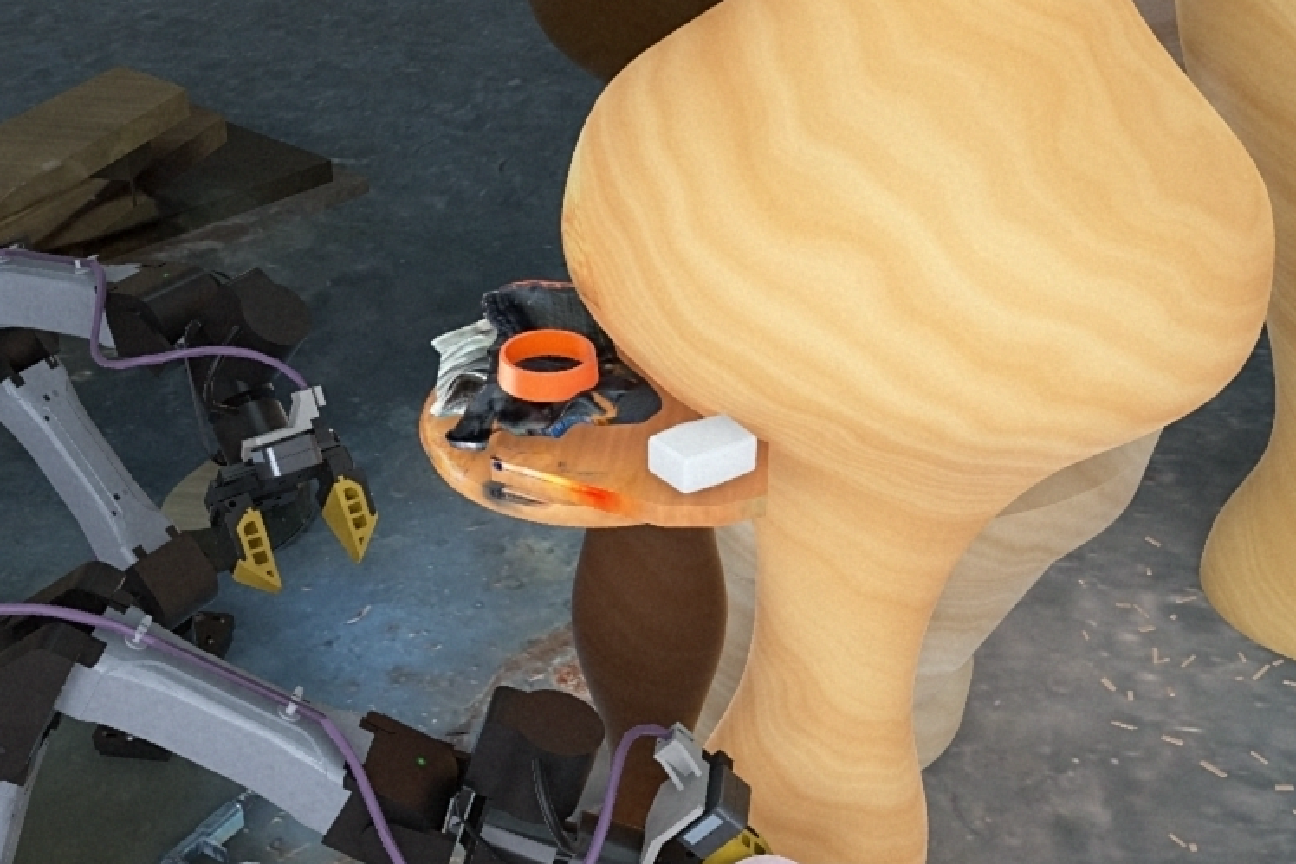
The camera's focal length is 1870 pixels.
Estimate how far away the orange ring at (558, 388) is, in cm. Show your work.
Real size ≈ 6.5 cm
Edge pixels: (498, 365), (597, 365)
Size in pixels = 597 − 498 = 99 px
Distance = focal length × real size / size in pixels = 1870 × 6.5 / 99 = 122.8 cm
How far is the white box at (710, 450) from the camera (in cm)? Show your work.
Real size ≈ 7.0 cm
Edge pixels: (649, 469), (755, 437)
Size in pixels = √((755 − 649)² + (469 − 437)²) = 111 px
Distance = focal length × real size / size in pixels = 1870 × 7.0 / 111 = 117.9 cm
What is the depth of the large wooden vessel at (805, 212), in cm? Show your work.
Real size ≈ 41.9 cm
Edge pixels: (605, 90), (1159, 427)
Size in pixels = √((1159 − 605)² + (427 − 90)²) = 648 px
Distance = focal length × real size / size in pixels = 1870 × 41.9 / 648 = 120.9 cm
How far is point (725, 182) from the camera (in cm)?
113.6
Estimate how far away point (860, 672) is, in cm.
140.8
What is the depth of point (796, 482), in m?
1.28
